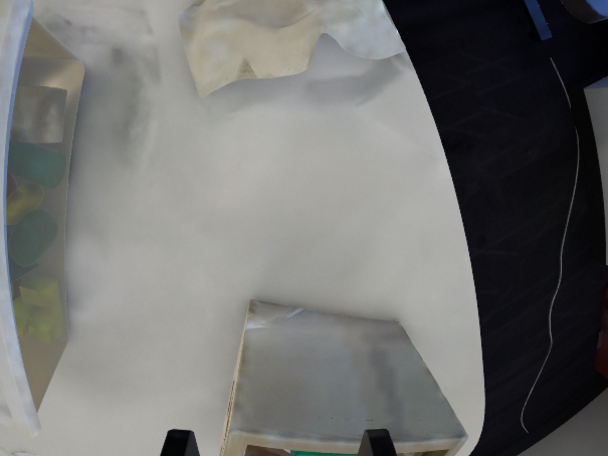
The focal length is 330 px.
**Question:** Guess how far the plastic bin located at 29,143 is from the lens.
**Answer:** Depth: 157 millimetres.

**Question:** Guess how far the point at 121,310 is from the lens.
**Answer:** Depth: 272 millimetres.

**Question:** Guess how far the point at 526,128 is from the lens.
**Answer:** Depth: 1013 millimetres.

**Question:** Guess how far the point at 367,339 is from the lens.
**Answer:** Depth: 252 millimetres.

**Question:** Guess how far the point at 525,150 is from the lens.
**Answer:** Depth: 1035 millimetres.

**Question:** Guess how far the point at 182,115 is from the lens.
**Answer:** Depth: 232 millimetres.

